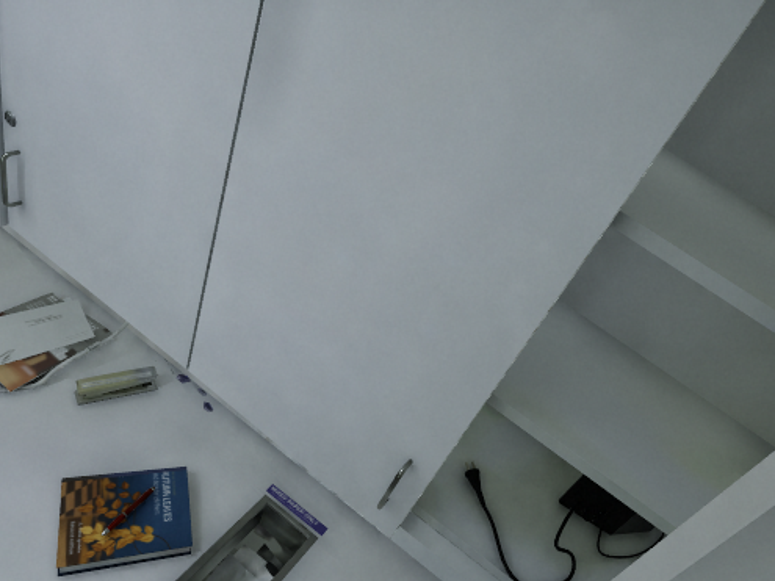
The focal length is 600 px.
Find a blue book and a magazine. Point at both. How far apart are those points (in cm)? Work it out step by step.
Blue book: pixel (155, 528), depth ≈ 123.6 cm
Magazine: pixel (19, 368), depth ≈ 138.9 cm
Offset in the image plane ≈ 50.1 cm
Depth offset = 138.9 - 123.6 = 15.3 cm
Total distance = √(offset in the image plane² + depth offset²) = √(50.1² + 15.3²) = 52.4 cm
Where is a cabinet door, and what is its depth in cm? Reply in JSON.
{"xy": [115, 209], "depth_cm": 92.6}
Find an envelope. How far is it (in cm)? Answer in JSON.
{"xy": [33, 340], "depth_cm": 145.1}
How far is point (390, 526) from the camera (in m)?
0.931
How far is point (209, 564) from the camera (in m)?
1.294
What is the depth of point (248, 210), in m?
0.794
